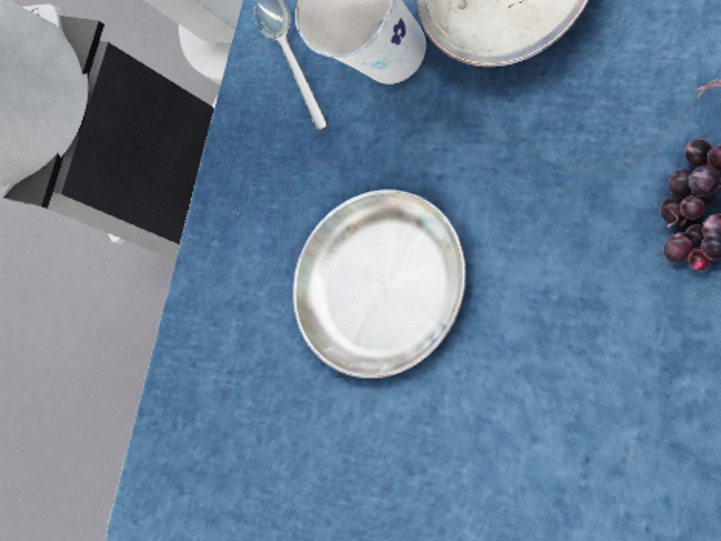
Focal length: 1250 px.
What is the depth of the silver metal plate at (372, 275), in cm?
93.6
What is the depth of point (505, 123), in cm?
90.1
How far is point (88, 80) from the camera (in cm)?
109.3
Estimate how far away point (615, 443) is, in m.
0.82
